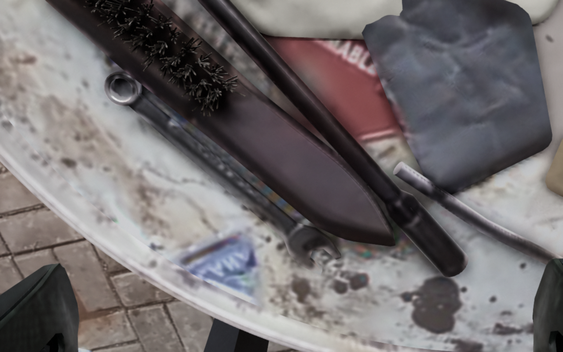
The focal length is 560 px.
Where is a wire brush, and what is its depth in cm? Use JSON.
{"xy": [252, 139], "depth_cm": 24.9}
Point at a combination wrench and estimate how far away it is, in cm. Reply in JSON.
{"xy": [294, 233], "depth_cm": 27.7}
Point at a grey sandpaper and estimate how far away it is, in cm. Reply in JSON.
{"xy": [436, 89], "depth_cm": 23.9}
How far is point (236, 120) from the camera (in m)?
0.246
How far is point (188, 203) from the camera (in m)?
0.281
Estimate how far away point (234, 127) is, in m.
0.247
